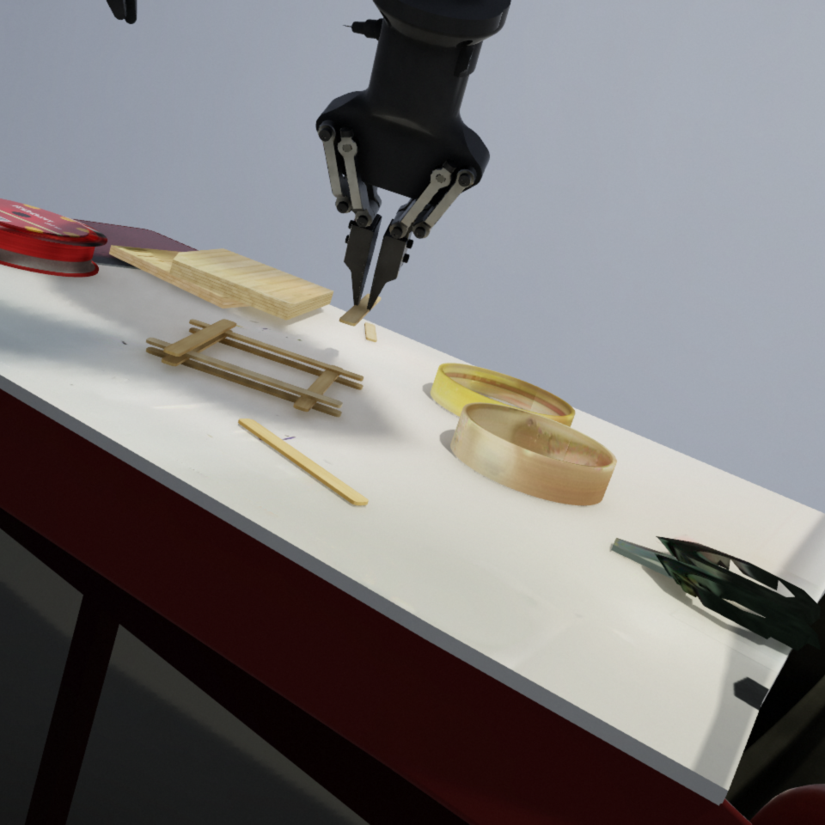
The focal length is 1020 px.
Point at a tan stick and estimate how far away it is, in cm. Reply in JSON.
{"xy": [256, 428], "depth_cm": 48.9}
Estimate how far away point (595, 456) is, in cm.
59.1
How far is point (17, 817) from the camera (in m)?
1.167
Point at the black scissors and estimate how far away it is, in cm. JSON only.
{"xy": [785, 624], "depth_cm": 44.0}
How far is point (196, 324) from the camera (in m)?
0.627
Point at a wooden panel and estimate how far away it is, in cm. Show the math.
Pixel: (230, 283)
Opposite edges: (177, 254), (317, 308)
Size in pixels = √((317 - 177)² + (308 - 254)²) = 150 px
Actual size ≈ 11.1 cm
Depth = focal length × actual size / size in pixels = 1020 × 11.1 / 150 = 75.5 cm
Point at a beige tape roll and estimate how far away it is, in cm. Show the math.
Pixel: (542, 472)
Opposite edges: (456, 426), (609, 482)
Size in pixels = √((609 - 456)² + (482 - 426)²) = 163 px
Actual size ≈ 8.8 cm
Depth = focal length × actual size / size in pixels = 1020 × 8.8 / 163 = 55.1 cm
